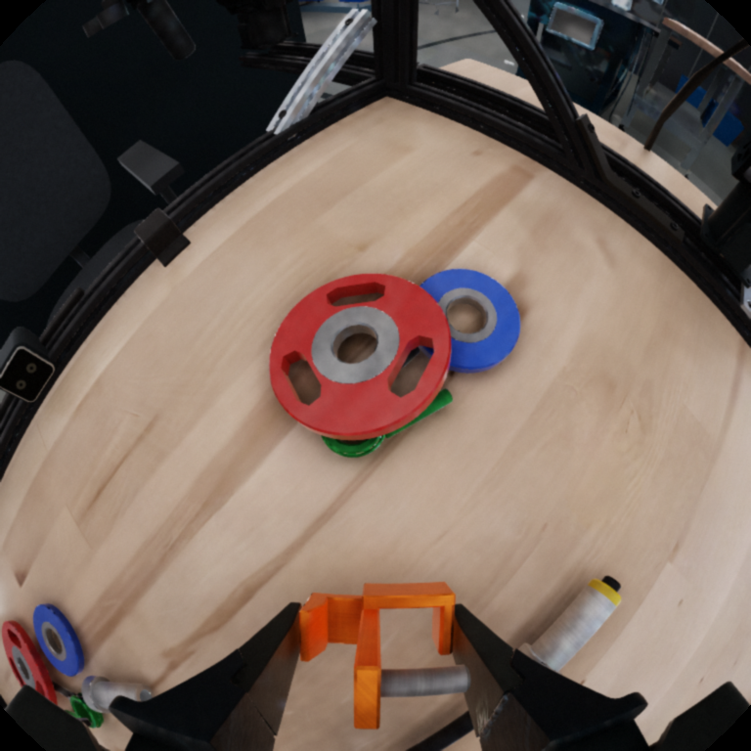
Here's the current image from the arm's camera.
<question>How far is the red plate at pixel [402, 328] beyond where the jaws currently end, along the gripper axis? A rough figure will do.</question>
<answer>0.08 m</answer>
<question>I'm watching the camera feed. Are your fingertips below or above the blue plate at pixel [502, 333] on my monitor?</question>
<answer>Below</answer>
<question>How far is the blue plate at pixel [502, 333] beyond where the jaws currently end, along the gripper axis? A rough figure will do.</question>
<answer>0.09 m</answer>
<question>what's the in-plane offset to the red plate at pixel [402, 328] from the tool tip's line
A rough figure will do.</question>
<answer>0.01 m right and 0.10 m up</answer>
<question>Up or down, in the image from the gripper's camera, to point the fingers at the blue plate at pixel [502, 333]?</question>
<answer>Up</answer>
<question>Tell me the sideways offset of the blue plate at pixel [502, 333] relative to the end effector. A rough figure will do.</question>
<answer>0.07 m right</answer>
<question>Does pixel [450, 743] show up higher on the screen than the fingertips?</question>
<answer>No</answer>
